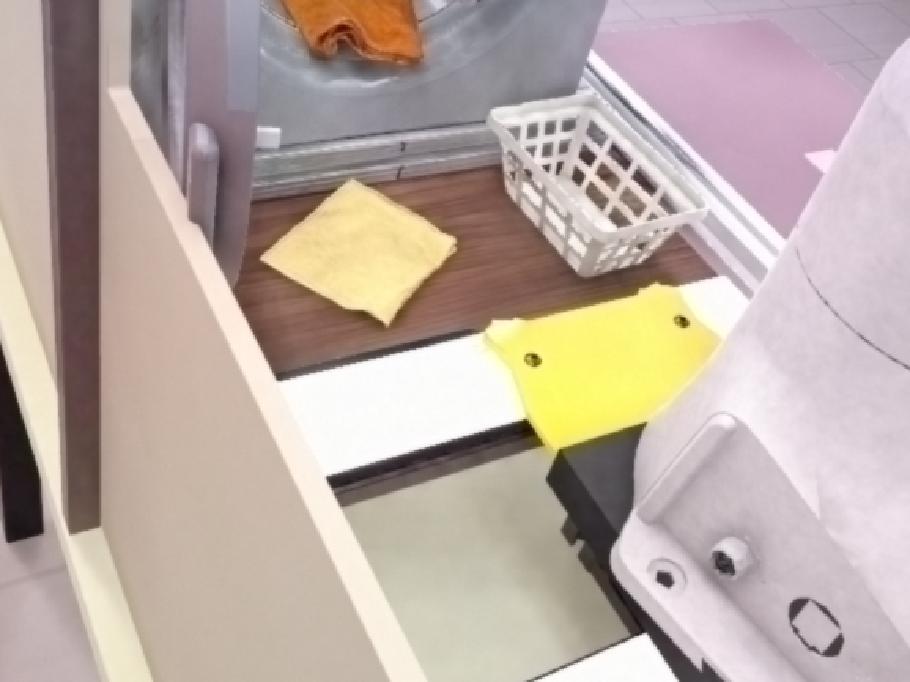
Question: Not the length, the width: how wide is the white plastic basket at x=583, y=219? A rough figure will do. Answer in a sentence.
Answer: Edge to edge, the white plastic basket at x=583, y=219 spans 10 centimetres.

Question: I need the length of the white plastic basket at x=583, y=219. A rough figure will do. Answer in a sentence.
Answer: A ruler laid along the white plastic basket at x=583, y=219 would read about 15 centimetres.

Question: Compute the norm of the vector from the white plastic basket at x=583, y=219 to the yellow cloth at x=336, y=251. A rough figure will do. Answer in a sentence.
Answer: Measured point to point, the white plastic basket at x=583, y=219 and the yellow cloth at x=336, y=251 are 17 centimetres apart.

